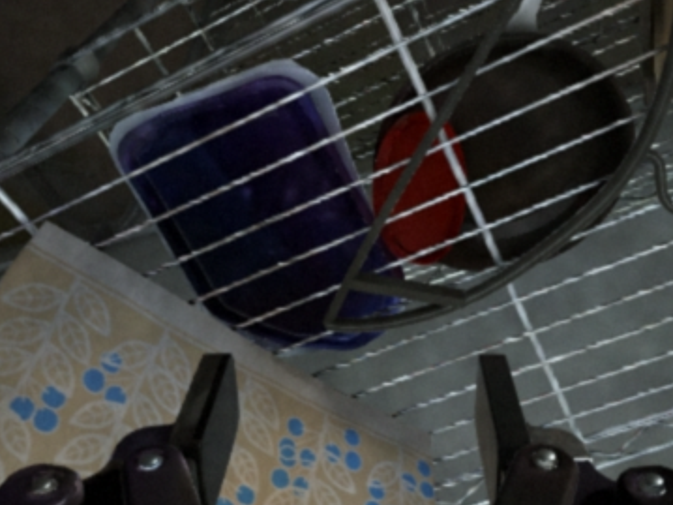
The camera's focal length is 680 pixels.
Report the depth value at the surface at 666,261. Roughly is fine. 95 cm.
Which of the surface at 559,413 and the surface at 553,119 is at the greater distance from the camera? The surface at 559,413.
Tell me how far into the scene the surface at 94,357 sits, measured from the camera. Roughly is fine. 37 cm.
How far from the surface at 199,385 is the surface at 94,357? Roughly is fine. 24 cm.
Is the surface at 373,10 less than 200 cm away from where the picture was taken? Yep.
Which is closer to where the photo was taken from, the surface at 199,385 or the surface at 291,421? The surface at 199,385.
